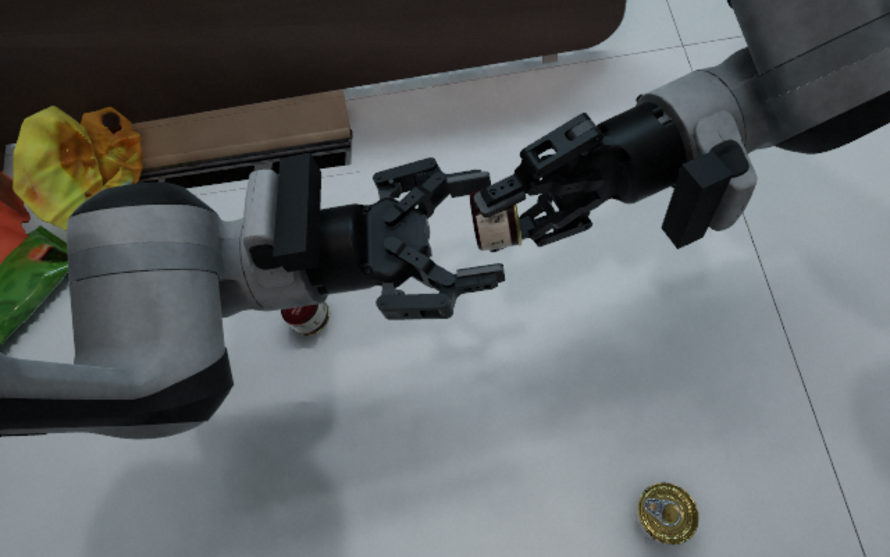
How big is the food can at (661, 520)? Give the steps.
Actual size ~ 5.6 cm
Endpoints: (646, 536), (688, 493)
Size in pixels = sqrt((688 - 646)**2 + (536 - 493)**2) = 60 px
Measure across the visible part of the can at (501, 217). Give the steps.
Actual size ~ 3.7 cm
Endpoints: (473, 222), (518, 215)
Size in pixels = sqrt((518 - 473)**2 + (222 - 215)**2) = 46 px
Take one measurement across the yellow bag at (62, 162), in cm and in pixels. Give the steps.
Actual size ~ 19.5 cm
Endpoints: (16, 194), (127, 118)
Size in pixels = sqrt((127 - 16)**2 + (194 - 118)**2) = 135 px
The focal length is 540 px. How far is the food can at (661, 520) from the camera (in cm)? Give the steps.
Distance from the camera = focal length * actual size / size in pixels = 540 * 5.6 / 60 = 50.4 cm
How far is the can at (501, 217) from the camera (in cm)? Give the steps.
Distance from the camera = focal length * actual size / size in pixels = 540 * 3.7 / 46 = 43.4 cm
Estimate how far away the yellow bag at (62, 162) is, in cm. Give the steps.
Distance from the camera = focal length * actual size / size in pixels = 540 * 19.5 / 135 = 78.0 cm
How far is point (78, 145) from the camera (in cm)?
79.5
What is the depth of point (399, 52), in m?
0.800
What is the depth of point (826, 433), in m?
0.545
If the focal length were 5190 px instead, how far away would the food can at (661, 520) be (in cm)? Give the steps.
Distance from the camera = focal length * actual size / size in pixels = 5190 * 5.6 / 60 = 484.4 cm
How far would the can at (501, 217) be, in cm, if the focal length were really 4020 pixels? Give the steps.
Distance from the camera = focal length * actual size / size in pixels = 4020 * 3.7 / 46 = 323.3 cm
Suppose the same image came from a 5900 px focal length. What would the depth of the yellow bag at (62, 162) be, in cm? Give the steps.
Distance from the camera = focal length * actual size / size in pixels = 5900 * 19.5 / 135 = 852.2 cm
